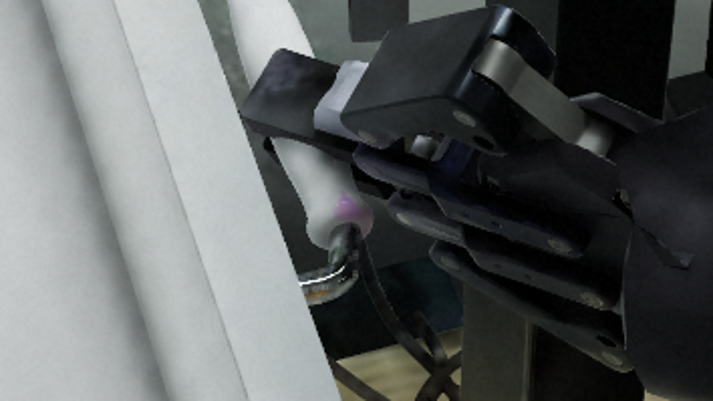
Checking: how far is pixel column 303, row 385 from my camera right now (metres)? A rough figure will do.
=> 0.74 meters.
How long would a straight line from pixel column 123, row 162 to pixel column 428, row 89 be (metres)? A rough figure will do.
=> 0.11 meters.
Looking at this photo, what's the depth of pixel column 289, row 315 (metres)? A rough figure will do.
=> 0.75 meters.
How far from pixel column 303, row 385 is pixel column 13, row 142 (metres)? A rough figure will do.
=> 0.22 meters.
